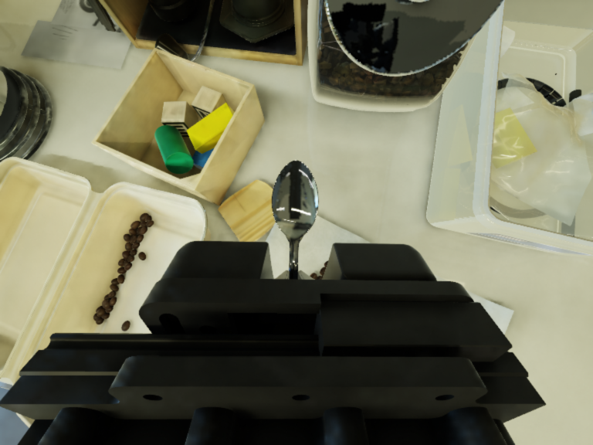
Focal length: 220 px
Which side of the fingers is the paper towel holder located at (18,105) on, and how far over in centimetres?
36.3 centimetres to the left
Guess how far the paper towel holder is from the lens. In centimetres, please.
approximately 29.0 centimetres
